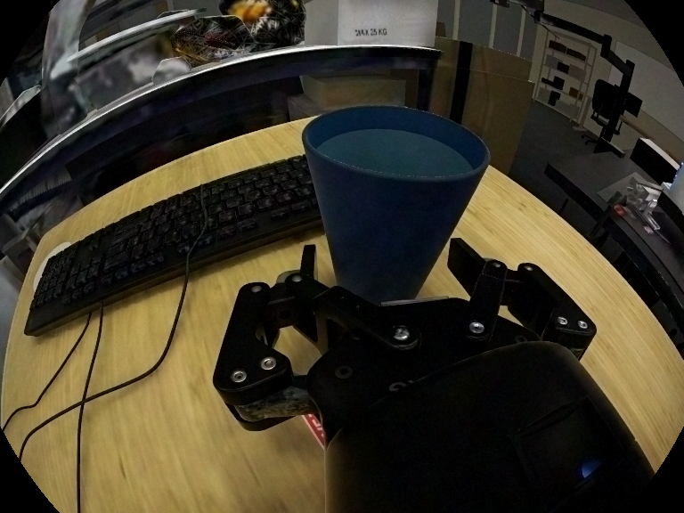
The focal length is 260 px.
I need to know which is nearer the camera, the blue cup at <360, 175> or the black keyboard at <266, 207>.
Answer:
Going with the blue cup.
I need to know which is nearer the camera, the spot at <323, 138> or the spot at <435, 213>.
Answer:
Going with the spot at <435, 213>.
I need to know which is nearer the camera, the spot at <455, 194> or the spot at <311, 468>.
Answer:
Going with the spot at <455, 194>.
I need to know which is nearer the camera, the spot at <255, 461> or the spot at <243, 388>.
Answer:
Going with the spot at <243, 388>.
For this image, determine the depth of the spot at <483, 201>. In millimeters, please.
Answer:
I'd estimate 275 millimetres.
